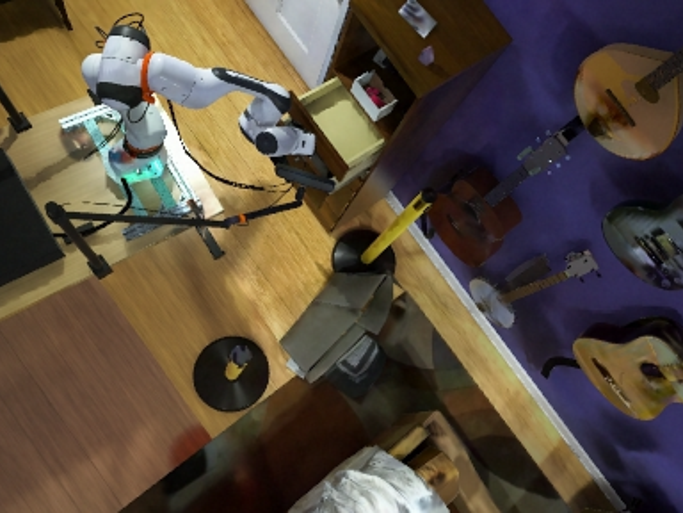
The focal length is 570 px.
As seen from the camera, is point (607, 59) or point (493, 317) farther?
point (493, 317)

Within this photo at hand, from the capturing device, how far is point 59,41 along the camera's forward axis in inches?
120.21

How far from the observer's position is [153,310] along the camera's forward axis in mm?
2811

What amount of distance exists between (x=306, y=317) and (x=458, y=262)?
84.1cm

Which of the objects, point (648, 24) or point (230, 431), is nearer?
point (648, 24)

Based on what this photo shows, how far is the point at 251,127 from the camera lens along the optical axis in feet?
5.627

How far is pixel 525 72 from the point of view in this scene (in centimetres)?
185.8

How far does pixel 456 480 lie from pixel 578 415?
107.2 centimetres

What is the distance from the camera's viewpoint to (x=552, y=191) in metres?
2.071

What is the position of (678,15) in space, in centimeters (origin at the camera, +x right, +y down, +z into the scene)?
(83.2, -59.5, 134.6)

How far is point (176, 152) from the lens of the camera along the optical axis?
7.408 ft

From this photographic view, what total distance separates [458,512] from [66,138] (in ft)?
7.160

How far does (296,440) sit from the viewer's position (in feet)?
9.127

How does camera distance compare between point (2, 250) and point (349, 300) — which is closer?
point (2, 250)

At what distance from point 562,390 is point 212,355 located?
175.4 centimetres

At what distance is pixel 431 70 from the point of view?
1.716 meters

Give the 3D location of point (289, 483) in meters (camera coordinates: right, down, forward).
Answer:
(-0.246, 1.077, 2.727)
